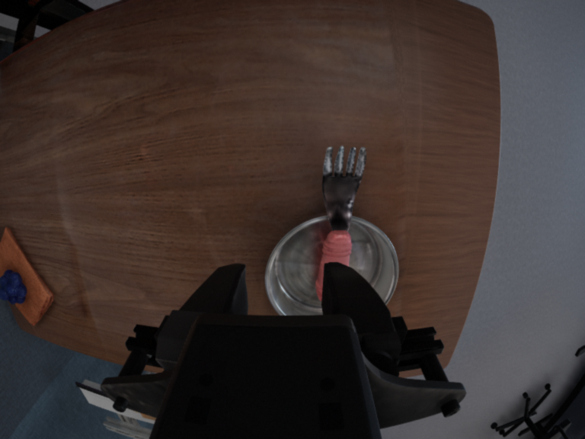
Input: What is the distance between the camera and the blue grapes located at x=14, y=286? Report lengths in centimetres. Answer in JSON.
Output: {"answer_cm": 20.1}
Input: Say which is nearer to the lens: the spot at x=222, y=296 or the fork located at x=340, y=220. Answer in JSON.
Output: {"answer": "spot at x=222, y=296"}
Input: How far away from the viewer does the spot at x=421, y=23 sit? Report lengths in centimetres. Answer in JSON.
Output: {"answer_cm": 16.5}
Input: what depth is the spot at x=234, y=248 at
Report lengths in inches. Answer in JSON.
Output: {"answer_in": 8.5}
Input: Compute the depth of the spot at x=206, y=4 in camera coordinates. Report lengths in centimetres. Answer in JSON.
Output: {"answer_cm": 16.1}
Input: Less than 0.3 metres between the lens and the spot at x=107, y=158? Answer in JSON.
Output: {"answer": true}
